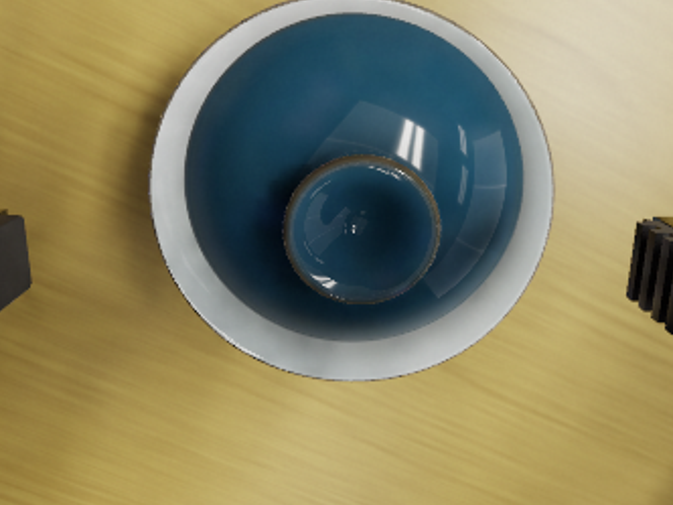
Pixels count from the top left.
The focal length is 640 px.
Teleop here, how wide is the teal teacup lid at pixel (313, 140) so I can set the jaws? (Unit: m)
Just about 0.069 m.
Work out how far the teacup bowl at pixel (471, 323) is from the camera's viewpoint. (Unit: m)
It's roughly 0.142 m from the lens.
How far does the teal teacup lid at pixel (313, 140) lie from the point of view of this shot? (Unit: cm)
I'd estimate 11.7 cm.
